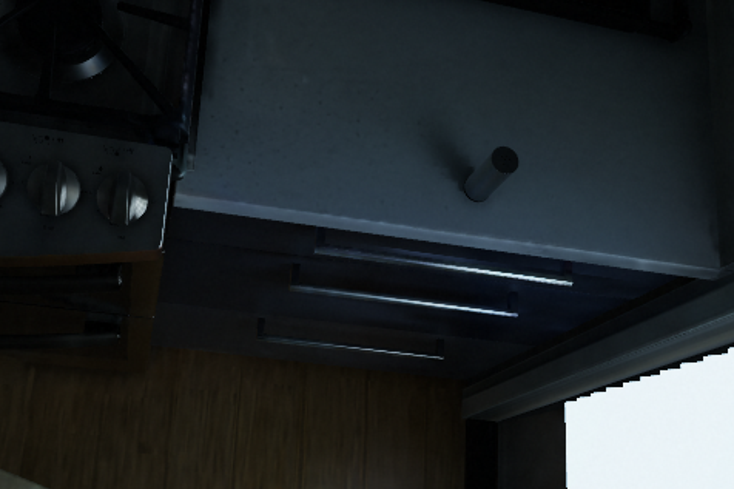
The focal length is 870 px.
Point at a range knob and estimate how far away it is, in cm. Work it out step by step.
Pixel: (119, 196)
Opposite edges: (104, 180), (140, 216)
Apparent span = √((140 − 104)² + (216 − 180)²) = 51 px
Actual span ≈ 5.0 cm
Depth = focal length × actual span ÷ apparent span = 870 × 5.0 ÷ 51 = 85.3 cm
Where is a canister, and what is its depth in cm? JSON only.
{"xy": [506, 164], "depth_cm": 93.8}
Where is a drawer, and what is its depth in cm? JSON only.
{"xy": [535, 312], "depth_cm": 135.3}
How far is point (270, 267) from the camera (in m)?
1.220
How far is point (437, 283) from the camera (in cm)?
124.3
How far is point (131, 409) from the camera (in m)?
1.757
